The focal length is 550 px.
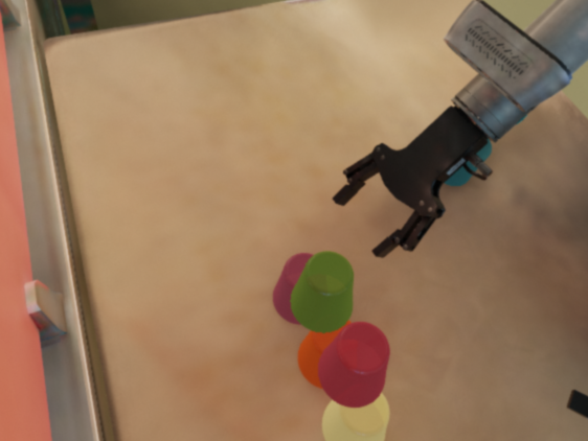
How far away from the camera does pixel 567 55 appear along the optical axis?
0.445 m

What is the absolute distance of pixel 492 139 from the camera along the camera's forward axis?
19.02 inches

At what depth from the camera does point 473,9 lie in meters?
0.407

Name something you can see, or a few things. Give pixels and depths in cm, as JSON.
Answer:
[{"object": "green cup", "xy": [329, 285], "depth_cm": 60.5}, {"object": "yellow cup", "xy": [347, 428], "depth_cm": 61.5}, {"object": "crimson cup", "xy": [361, 384], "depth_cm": 57.6}]

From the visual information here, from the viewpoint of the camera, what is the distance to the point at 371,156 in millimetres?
541
